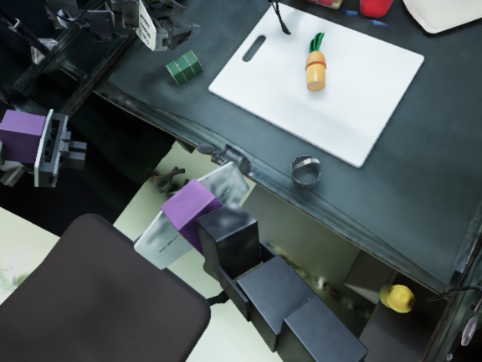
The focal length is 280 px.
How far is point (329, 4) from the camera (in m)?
0.64
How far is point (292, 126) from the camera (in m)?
0.56
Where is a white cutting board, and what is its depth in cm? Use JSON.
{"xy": [342, 120], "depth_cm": 55.1}
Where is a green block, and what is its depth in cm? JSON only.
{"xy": [183, 67], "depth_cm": 60.9}
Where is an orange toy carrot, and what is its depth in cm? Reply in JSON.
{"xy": [319, 37], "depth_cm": 58.7}
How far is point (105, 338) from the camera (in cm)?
65.9
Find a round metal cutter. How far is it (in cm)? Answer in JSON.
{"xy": [299, 159], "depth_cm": 52.6}
